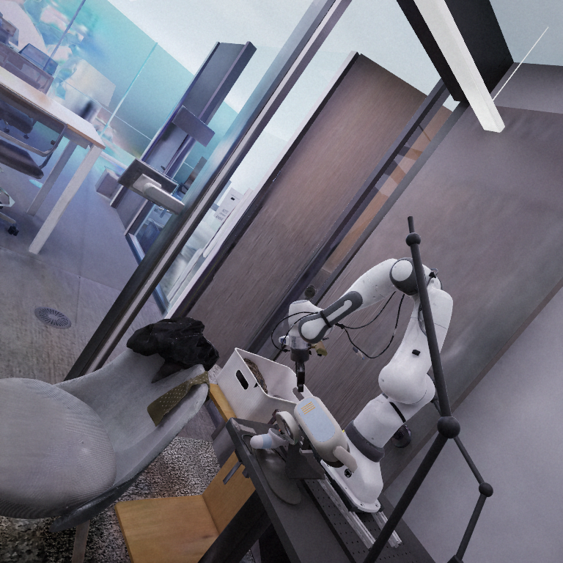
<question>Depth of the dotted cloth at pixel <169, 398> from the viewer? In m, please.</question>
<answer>1.31 m</answer>
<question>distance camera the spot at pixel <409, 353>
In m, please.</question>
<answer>1.14 m</answer>
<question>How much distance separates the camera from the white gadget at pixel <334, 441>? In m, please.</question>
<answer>0.96 m</answer>
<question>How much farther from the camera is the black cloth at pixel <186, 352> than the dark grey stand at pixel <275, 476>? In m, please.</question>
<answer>0.28 m</answer>
